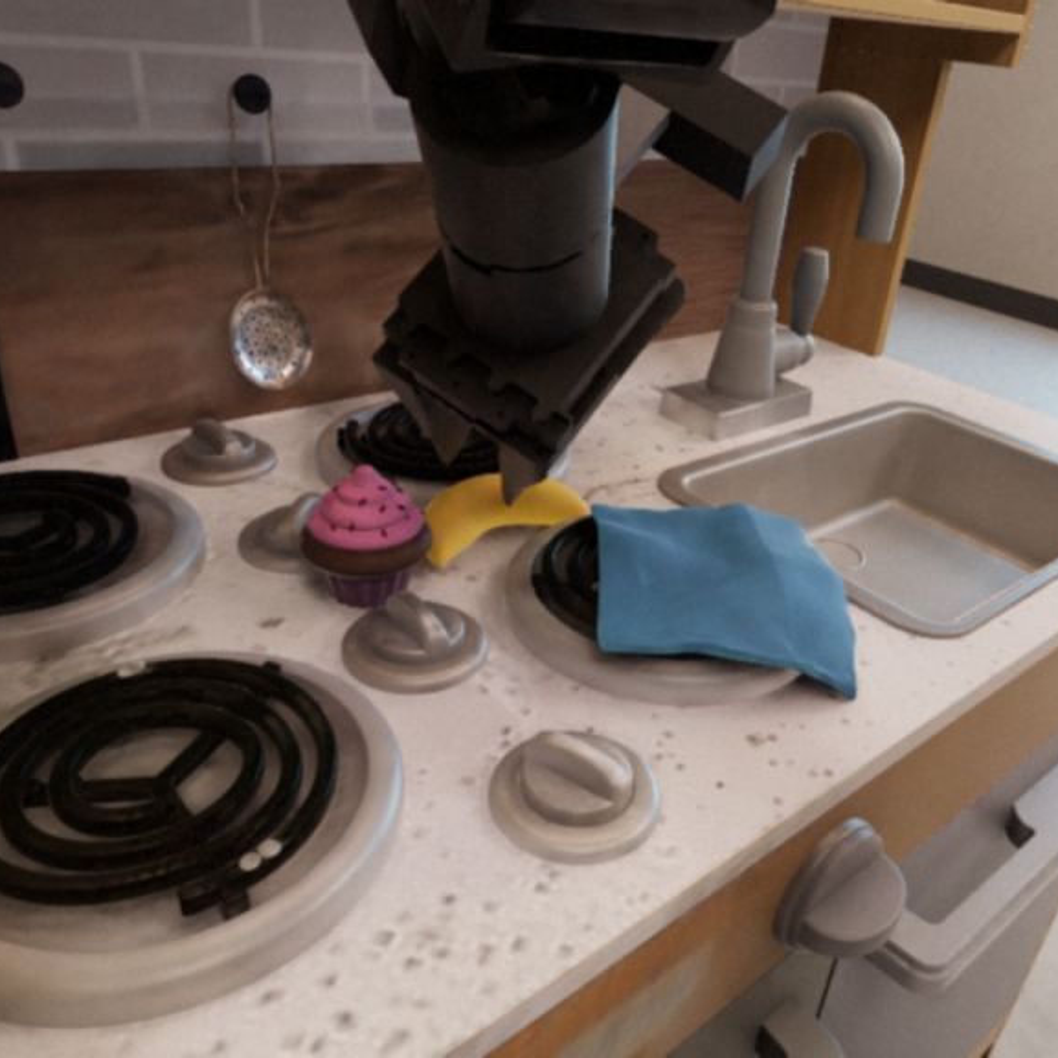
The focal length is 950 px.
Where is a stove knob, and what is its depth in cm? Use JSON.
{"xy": [550, 772], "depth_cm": 29.4}
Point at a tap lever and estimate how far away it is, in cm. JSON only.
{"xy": [805, 291], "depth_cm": 59.9}
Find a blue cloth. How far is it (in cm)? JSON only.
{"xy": [766, 603], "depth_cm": 36.2}
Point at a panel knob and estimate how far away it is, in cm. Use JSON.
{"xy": [862, 877], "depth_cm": 35.2}
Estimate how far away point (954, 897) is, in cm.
50.8
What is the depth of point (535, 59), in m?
0.231
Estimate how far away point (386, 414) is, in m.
0.514
